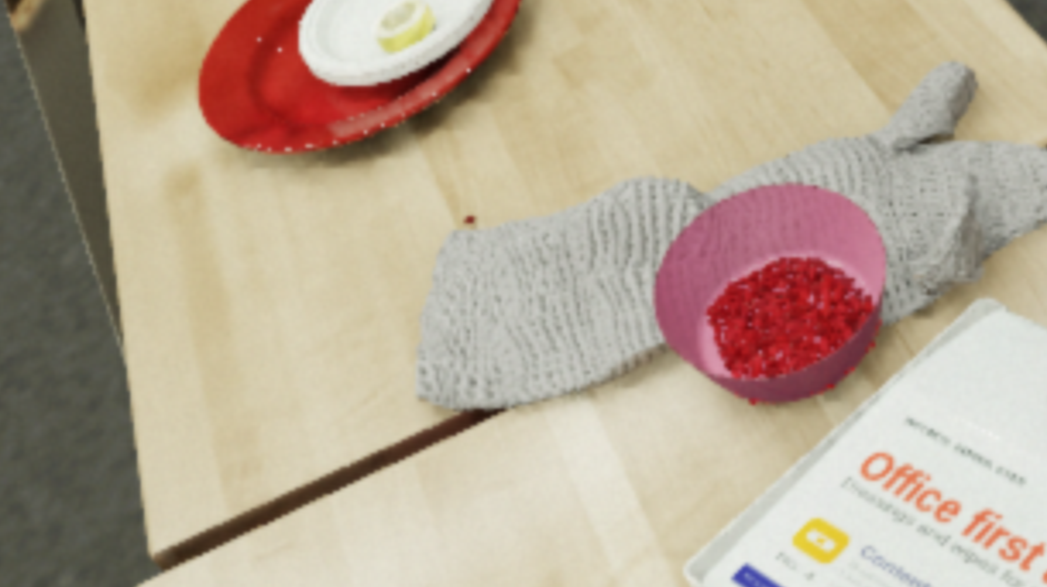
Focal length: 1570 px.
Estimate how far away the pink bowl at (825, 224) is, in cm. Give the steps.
Physical span ≈ 11.9 cm
Opposite edges: (652, 291), (884, 291)
Apparent span = 884 - 652 = 232 px
Depth = focal length * physical span / apparent span = 1570 * 11.9 / 232 = 80.5 cm
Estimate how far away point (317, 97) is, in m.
1.143
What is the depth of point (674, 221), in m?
0.874
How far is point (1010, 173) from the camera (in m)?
0.845
